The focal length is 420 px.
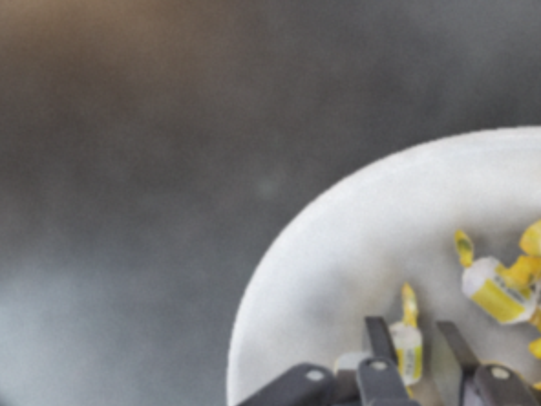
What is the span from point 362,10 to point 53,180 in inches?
9.64

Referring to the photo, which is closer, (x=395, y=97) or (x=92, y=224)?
(x=395, y=97)

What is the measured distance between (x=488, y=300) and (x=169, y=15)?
20.8 cm

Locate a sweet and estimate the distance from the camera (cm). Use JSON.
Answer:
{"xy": [479, 282], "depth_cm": 13.3}

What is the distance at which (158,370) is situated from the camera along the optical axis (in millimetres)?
275

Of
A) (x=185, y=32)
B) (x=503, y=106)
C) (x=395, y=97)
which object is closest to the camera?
(x=503, y=106)

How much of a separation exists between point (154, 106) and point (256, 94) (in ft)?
0.23

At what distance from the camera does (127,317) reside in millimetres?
289

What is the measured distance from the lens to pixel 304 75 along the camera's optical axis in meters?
0.19

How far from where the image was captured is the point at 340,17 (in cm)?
18.1

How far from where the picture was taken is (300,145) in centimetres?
19.7

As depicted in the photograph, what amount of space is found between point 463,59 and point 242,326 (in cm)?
12.3

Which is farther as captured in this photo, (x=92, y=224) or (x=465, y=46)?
(x=92, y=224)

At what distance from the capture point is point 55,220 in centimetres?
32.5

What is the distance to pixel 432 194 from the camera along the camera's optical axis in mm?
110

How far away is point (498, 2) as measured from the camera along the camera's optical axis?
14.5cm

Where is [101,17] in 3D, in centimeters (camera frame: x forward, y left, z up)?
(27.1, 9.2, 10.3)

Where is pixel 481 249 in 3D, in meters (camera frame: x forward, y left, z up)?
(0.143, -0.079, -0.018)
